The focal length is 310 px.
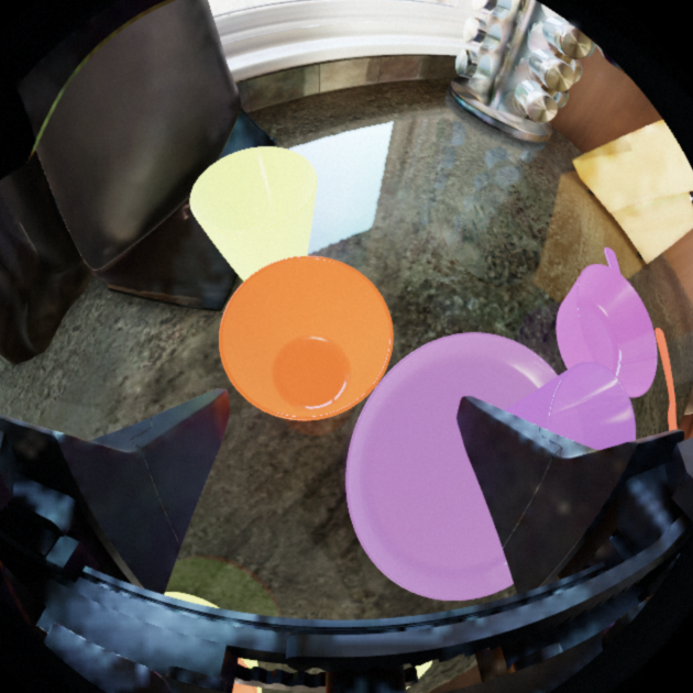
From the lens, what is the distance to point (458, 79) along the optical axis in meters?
0.360

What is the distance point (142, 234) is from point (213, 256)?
66 mm

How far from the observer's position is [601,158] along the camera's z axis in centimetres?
27.1

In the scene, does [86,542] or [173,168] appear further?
[173,168]

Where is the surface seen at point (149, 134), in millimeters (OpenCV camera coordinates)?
(-136, -150, 153)

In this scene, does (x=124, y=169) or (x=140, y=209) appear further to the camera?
(x=140, y=209)

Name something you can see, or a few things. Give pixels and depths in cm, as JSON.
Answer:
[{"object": "purple bowl", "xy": [594, 305], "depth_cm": 24.7}, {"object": "orange knife", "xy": [668, 369], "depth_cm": 23.5}, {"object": "orange cup", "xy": [277, 349], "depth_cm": 20.6}, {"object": "wooden knife block", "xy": [628, 179], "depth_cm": 25.0}, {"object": "yellow cup", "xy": [254, 196], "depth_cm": 20.6}]

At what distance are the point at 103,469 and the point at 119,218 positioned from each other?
0.221 meters

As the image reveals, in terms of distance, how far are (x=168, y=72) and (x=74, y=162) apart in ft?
0.290

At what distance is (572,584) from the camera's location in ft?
0.123

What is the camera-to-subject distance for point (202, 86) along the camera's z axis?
0.150m

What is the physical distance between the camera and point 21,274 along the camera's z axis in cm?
19.1

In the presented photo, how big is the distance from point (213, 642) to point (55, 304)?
325 millimetres

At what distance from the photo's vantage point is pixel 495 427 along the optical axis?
8.7cm

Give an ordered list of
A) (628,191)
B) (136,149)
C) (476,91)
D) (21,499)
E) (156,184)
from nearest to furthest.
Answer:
(21,499) → (136,149) → (156,184) → (628,191) → (476,91)

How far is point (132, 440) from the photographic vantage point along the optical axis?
0.058 m

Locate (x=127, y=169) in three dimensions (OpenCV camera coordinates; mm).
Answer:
(-155, -129, 160)

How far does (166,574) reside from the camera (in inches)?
2.31
